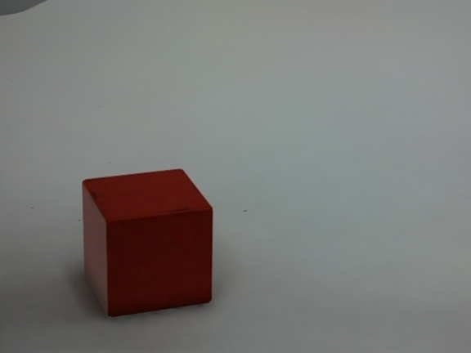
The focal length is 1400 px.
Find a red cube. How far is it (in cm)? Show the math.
Position in the image: (157, 216)
Opposite edges: (141, 173), (156, 310)
Span in pixels = √((156 − 141)² + (310 − 173)²) = 138 px
Actual span ≈ 6.8 cm
Distance from the camera = focal length × actual span ÷ span in pixels = 1400 × 6.8 ÷ 138 = 69.0 cm
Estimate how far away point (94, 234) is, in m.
0.655
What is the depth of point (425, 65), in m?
1.009
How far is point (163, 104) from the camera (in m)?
0.913
